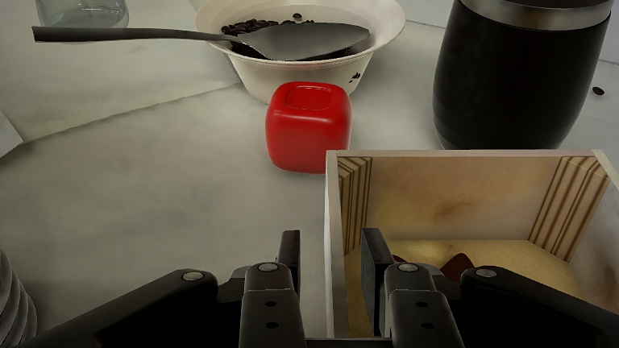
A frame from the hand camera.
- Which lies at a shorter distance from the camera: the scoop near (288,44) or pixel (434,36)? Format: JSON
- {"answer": "scoop near (288,44)"}
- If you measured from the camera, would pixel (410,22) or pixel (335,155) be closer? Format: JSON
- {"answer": "pixel (335,155)"}
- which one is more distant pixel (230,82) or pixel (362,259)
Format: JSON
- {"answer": "pixel (230,82)"}
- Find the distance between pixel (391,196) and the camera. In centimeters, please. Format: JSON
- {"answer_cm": 25.4}
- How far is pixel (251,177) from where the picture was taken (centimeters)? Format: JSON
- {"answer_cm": 32.2}
